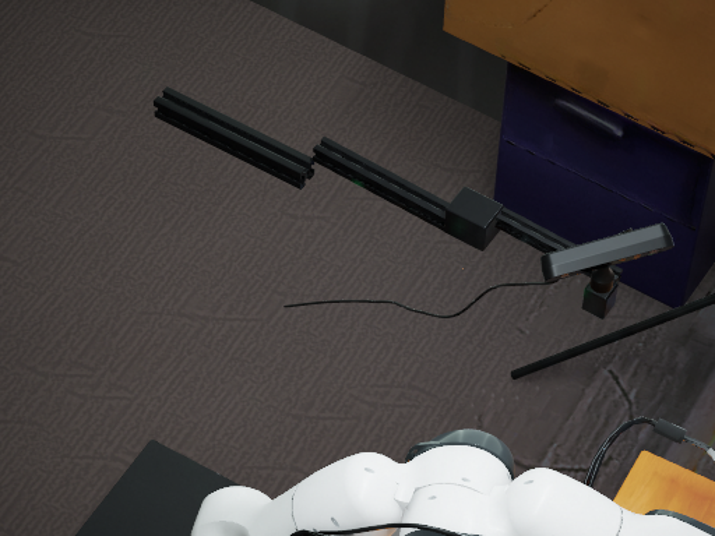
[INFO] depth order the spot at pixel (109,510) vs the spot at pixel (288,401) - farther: the spot at pixel (288,401)
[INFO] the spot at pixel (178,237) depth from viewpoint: 4.51 metres
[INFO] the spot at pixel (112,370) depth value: 4.31 metres
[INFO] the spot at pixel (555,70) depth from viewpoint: 4.11 metres
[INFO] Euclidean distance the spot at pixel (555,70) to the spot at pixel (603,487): 0.75 metres
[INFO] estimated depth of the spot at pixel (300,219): 4.54 metres
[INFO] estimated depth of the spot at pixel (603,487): 4.17 metres
